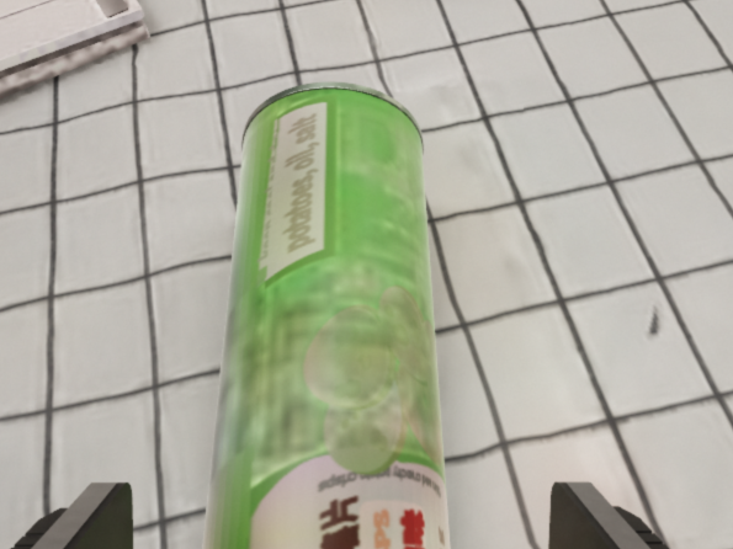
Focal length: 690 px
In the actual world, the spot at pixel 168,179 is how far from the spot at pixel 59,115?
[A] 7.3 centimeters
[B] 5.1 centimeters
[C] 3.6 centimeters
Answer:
A
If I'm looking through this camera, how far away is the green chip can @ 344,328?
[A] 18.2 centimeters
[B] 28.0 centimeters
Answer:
A
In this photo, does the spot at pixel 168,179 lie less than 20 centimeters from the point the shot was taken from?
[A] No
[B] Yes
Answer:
A
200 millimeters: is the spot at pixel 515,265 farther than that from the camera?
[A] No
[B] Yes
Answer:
B
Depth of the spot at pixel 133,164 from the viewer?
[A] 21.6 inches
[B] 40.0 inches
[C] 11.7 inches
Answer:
C
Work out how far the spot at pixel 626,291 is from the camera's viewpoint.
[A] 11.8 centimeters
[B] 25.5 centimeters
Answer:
B
